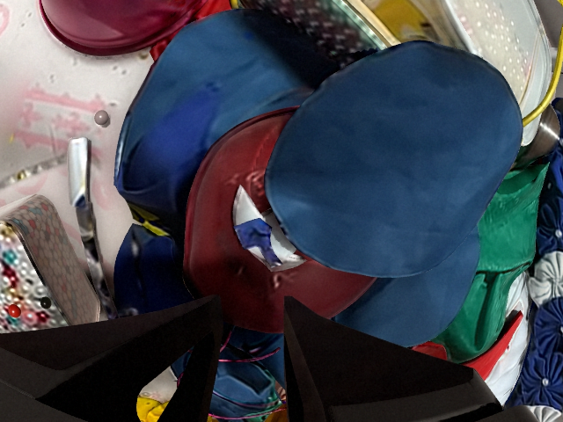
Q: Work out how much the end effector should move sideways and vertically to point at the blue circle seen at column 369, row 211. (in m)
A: Right by 0.047 metres, up by 0.029 metres
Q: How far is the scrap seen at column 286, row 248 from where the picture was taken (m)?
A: 0.157 metres
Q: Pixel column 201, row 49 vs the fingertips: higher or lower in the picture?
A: Higher
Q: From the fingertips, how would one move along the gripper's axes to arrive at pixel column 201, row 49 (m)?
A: Left by 0.028 metres, up by 0.104 metres, forward by 0.045 metres
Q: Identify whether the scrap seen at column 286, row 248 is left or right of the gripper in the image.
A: Right
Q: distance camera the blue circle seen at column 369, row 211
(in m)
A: 0.118 metres
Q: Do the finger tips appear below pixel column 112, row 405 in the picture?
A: No
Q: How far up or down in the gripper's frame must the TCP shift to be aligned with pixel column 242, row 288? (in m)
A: Down by 0.019 metres
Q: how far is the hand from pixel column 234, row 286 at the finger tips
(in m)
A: 0.054 metres
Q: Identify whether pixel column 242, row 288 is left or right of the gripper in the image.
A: Left
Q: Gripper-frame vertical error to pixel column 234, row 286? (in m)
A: Down by 0.016 metres
